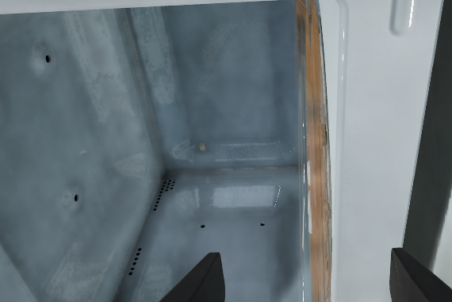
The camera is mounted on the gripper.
1. If we only count the gripper's forward direction, how far is the turntable plate at (316, 246) from the fingertips in cm?
around 1.5 centimeters
2. If we only count the gripper's forward direction, how far is point (268, 63) from the fingertips in cm?
around 33.0 centimeters
3. If we only count the gripper's forward direction, how far is point (70, 164) from the fingertips in cm?
around 19.7 centimeters
4. If we only count the gripper's forward direction, how far is point (422, 58) from the fingertips in cm?
around 3.7 centimeters
5. Side of point (70, 164) with respect to the end effector: left or right?
left
6. To get my fingers lined up with the turntable plate at (316, 246), which way and how far do I move sideways in cm?
right by 0.4 centimeters
7. Horizontally speaking, is point (268, 63) right of the tool tip? (yes/no)
no
8. sideways + vertical offset from gripper axis to point (422, 58)
I need it in cm.
right by 3.5 centimeters, up by 4.8 centimeters
